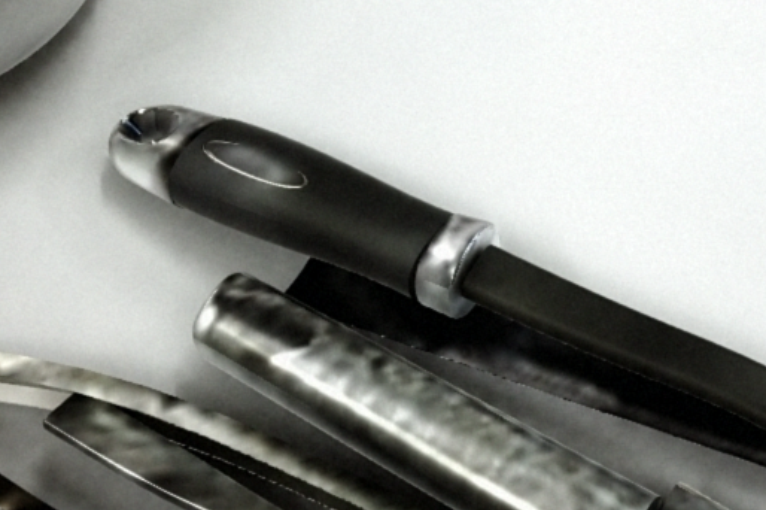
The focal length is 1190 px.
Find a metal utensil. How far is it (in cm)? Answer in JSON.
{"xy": [100, 443], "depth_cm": 27.6}
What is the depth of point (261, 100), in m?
0.365
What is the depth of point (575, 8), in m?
0.372
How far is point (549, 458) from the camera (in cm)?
25.5
